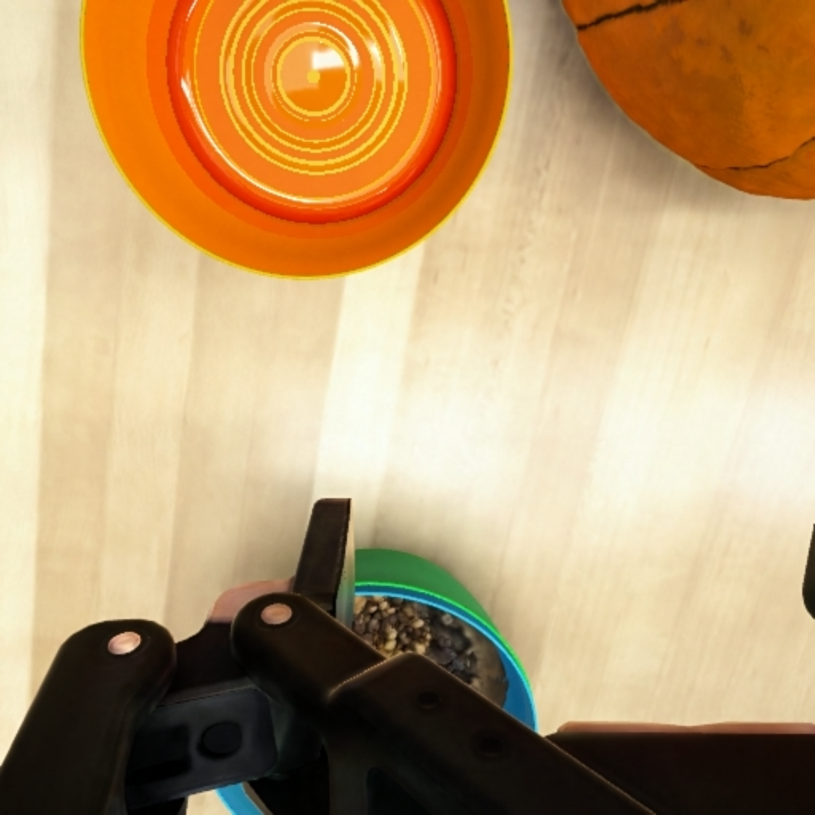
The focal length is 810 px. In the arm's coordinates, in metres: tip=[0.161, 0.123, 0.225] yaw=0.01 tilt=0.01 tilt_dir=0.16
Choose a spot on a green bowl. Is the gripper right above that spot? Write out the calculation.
Green bowl: at (384, 572)
Spot straight below the gripper: (489, 348)
Gap right in the picture ≈ -0.038 m
Gap up in the picture ≈ -0.074 m
Picture right, in the arm's axes = (cos(yaw), sin(yaw)) = (cos(0.01), sin(0.01)) = (1.000, 0.010)
Picture up, in the arm's axes = (-sin(yaw), cos(yaw)) = (-0.010, 1.000)
Move = gap right * picture right + gap up * picture up = -0.038 * (1.000, 0.010) + (-0.074) * (-0.010, 1.000) = (-0.037, -0.074) m
Goal = tip + move = (0.161, 0.123) + (-0.037, -0.074) = (0.124, 0.049) m
Length of the move = sqrt((-0.037)^2 + (-0.074)^2) = 0.083 m
Lined up (within 0.02 m)? 0.083 >= 0.02, so no
